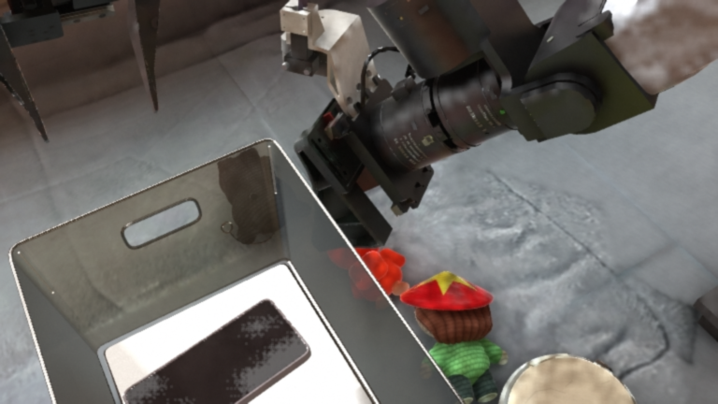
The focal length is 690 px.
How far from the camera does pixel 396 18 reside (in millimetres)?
415

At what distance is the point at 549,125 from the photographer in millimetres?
400

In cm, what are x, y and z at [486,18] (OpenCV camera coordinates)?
(7.5, -10.8, 40.5)

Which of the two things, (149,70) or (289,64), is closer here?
(289,64)

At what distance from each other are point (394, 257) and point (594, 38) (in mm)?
277

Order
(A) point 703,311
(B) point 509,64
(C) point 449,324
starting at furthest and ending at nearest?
(A) point 703,311 > (C) point 449,324 > (B) point 509,64

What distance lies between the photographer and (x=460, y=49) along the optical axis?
42.2 centimetres

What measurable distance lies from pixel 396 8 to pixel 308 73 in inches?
3.47

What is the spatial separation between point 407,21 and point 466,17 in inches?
1.41

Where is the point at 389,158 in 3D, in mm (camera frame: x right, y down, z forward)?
(22, -31, 493)

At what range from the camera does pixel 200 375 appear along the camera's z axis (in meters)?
0.541

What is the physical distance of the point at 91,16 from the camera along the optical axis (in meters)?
0.551

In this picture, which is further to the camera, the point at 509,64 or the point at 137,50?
the point at 137,50

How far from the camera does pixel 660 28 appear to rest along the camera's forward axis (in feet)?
1.142

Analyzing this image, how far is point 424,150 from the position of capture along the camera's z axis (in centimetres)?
47.8

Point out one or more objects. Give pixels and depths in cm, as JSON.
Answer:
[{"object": "black phone", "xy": [205, 367], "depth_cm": 54.5}, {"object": "crochet doll", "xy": [456, 337], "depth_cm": 52.7}]

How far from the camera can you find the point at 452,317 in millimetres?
526

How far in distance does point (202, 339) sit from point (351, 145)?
20.7cm
